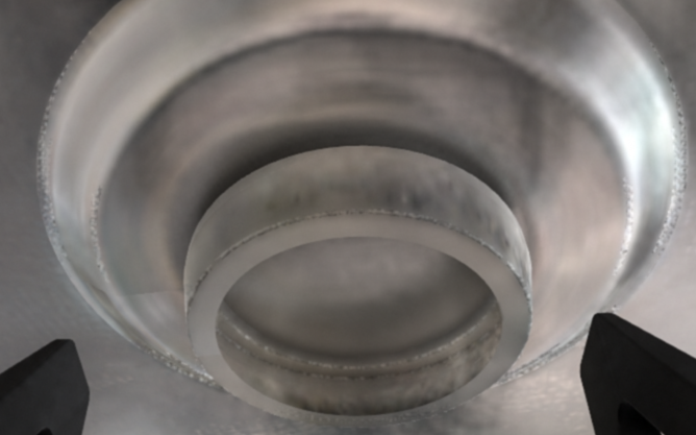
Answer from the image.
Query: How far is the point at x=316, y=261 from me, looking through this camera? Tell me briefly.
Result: The point at x=316, y=261 sits about 12.7 centimeters away.
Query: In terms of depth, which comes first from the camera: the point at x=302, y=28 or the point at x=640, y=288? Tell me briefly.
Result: Looks like the point at x=302, y=28.
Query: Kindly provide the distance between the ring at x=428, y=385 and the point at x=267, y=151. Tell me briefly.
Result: It's about 6.6 centimeters.
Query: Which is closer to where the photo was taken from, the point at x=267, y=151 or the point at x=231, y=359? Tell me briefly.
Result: Pretty sure it's the point at x=267, y=151.
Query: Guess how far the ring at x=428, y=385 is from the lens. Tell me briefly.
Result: Estimated at 14.1 centimeters.
